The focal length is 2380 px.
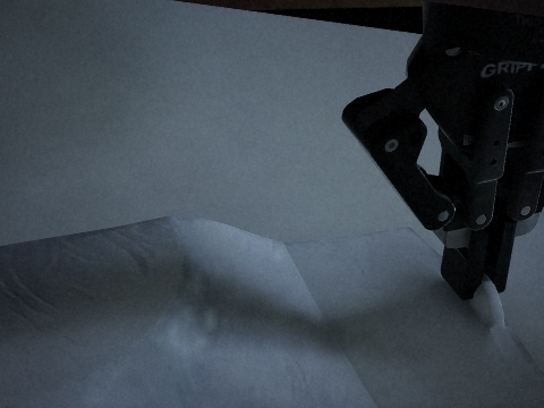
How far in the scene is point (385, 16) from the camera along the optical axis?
1.30m

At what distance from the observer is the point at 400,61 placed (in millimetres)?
1184

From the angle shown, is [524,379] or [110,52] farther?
[110,52]

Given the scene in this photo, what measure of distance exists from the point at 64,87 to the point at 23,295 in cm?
24.0

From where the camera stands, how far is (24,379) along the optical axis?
2.868ft

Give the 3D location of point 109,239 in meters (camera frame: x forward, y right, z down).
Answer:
(0.946, -0.065, 0.014)

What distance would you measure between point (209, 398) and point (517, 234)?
0.15 metres

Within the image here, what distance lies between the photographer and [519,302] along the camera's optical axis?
1.03 m

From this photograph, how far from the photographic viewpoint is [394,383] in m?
0.95

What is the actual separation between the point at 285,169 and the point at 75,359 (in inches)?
9.38

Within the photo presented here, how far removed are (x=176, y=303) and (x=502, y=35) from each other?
0.541 ft

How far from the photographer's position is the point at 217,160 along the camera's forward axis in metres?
1.10

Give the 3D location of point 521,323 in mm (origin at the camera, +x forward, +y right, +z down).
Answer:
(1018, 107, 51)

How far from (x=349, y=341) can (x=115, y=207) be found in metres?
0.15

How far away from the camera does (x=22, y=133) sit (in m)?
1.10

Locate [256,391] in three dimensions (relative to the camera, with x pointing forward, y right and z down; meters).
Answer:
(0.917, -0.006, 0.072)

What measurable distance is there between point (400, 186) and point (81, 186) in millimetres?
212

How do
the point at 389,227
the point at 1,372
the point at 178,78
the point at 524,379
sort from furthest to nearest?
the point at 178,78 > the point at 389,227 > the point at 524,379 > the point at 1,372

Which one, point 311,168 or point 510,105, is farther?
point 311,168

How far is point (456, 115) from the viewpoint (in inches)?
35.56

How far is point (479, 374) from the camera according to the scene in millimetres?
949

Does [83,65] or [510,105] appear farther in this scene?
[83,65]

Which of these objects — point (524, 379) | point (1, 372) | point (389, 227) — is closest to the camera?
point (1, 372)
